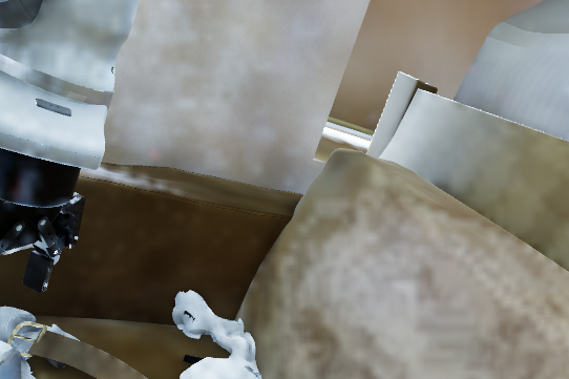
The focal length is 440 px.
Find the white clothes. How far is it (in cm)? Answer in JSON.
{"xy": [207, 378], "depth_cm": 67.1}
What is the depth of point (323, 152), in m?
1.113
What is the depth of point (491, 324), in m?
0.461
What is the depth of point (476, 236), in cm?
56.5
